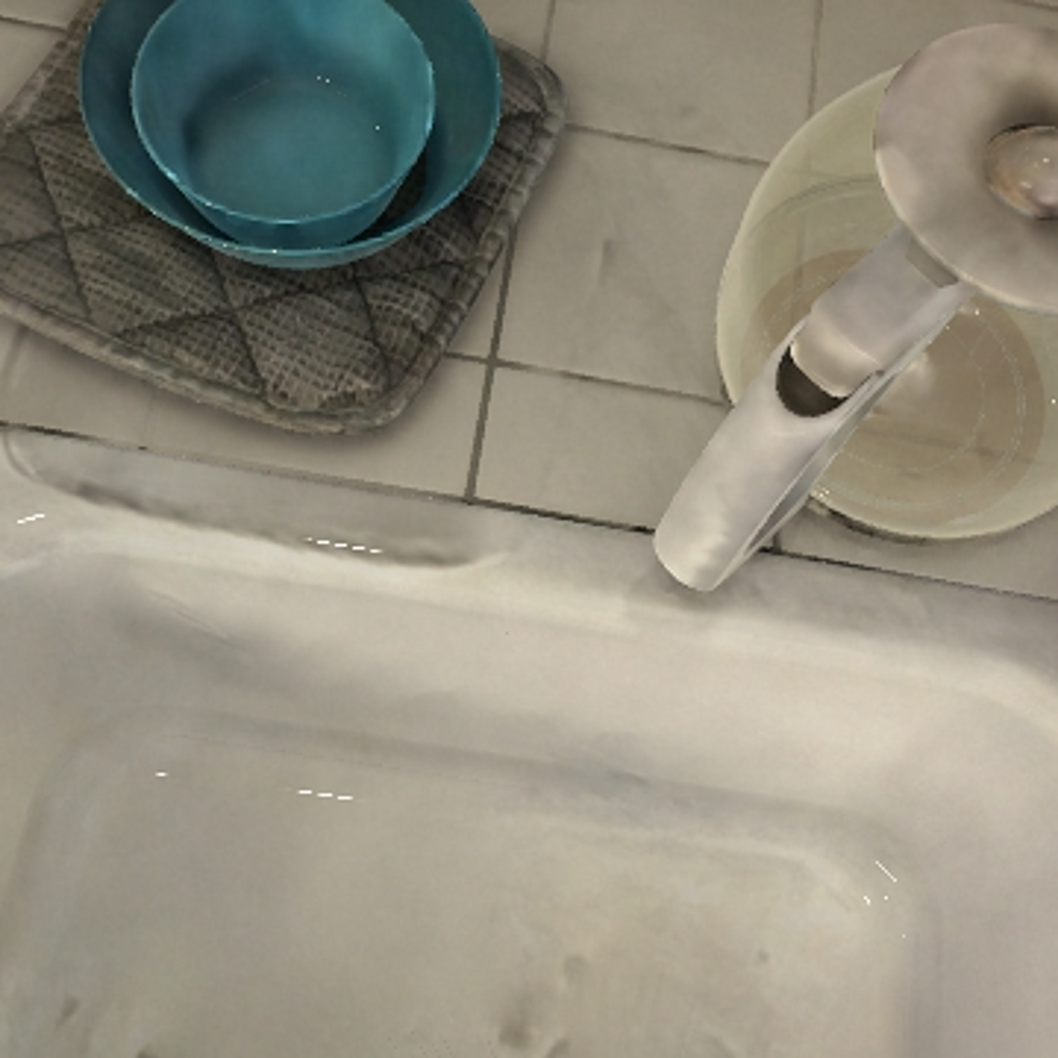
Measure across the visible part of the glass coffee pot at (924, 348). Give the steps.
True size ≈ 16.9 cm
Opposite edges: (894, 543), (1029, 23)
Apparent size = √((1029 - 894)² + (543 - 23)²) = 537 px
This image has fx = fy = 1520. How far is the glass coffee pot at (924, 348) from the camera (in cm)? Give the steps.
Depth = focal length × true size / apparent size = 1520 × 16.9 / 537 = 47.8 cm
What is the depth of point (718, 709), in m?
0.590
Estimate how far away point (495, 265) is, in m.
0.570
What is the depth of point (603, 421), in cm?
55.0
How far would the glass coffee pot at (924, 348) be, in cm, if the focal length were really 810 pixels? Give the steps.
Depth = focal length × true size / apparent size = 810 × 16.9 / 537 = 25.5 cm
